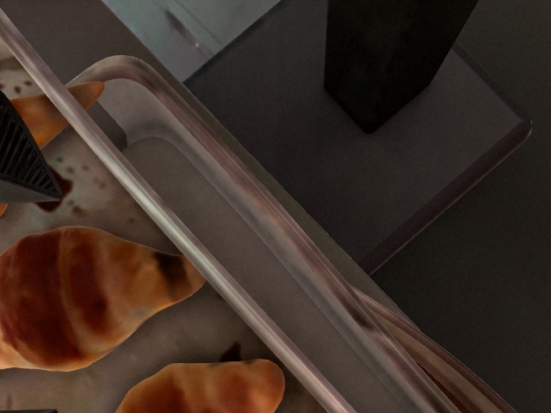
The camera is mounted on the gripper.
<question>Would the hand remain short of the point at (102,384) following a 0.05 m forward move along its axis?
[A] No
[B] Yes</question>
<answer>[A] No</answer>
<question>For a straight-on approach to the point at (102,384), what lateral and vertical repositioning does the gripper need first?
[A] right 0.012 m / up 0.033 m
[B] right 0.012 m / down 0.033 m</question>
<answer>[B] right 0.012 m / down 0.033 m</answer>
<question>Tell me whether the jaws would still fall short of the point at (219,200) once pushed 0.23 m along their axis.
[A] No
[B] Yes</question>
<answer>[A] No</answer>
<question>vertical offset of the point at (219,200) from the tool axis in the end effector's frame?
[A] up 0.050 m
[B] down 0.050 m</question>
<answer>[A] up 0.050 m</answer>
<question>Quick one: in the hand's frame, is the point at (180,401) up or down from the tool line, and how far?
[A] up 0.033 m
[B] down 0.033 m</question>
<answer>[B] down 0.033 m</answer>
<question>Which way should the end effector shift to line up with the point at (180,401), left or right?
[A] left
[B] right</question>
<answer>[B] right</answer>
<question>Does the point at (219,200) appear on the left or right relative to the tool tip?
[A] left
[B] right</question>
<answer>[B] right</answer>
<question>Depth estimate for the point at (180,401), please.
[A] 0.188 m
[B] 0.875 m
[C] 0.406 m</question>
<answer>[A] 0.188 m</answer>
